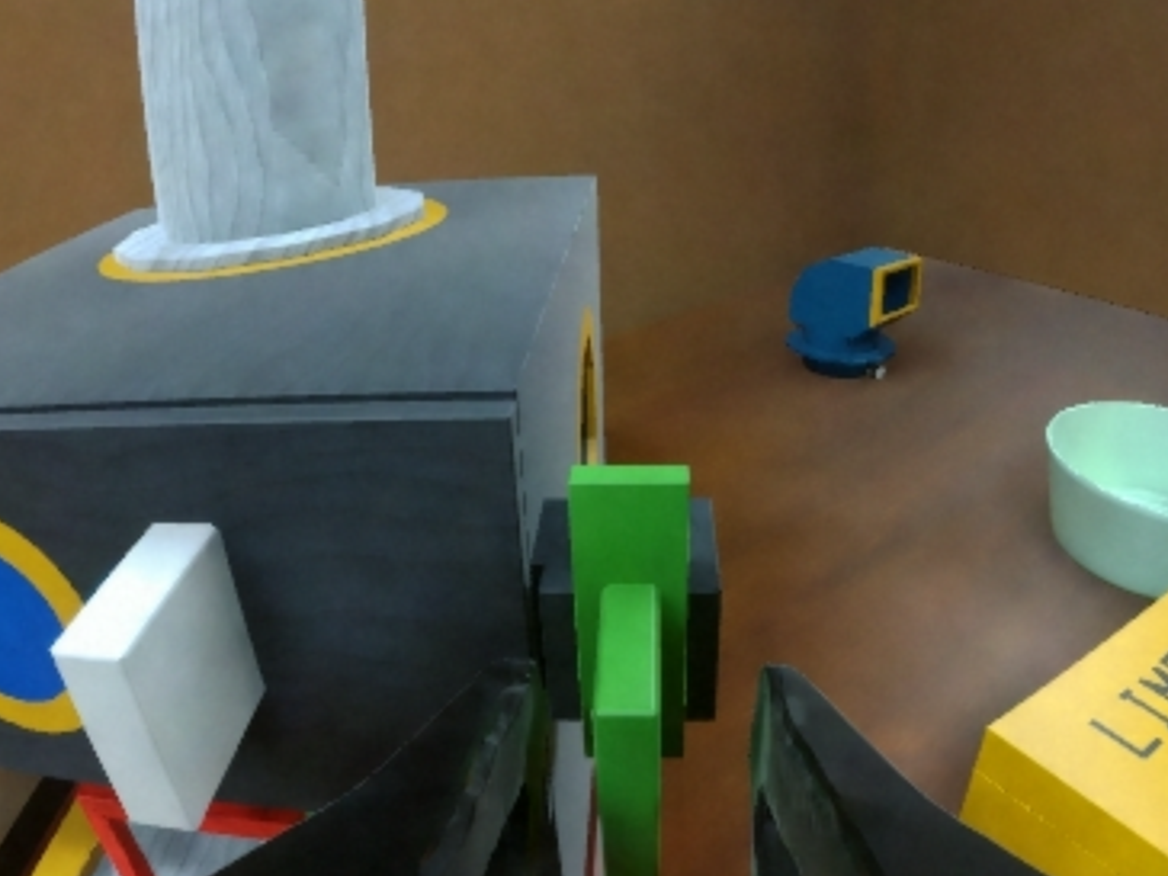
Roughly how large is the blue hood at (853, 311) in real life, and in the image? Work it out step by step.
True span: about 8.0 cm
Edges: (849, 378), (858, 250)
Span in pixels = sqrt((858 - 849)^2 + (378 - 250)^2) = 128 px
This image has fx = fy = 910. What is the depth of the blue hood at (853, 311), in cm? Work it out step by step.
Depth = focal length * true span / span in pixels = 910 * 8.0 / 128 = 56.9 cm
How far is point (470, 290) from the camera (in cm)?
13.0
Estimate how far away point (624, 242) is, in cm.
61.3
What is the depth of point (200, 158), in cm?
15.1
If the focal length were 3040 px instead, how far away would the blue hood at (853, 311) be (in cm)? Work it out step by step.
Depth = focal length * true span / span in pixels = 3040 * 8.0 / 128 = 190.0 cm
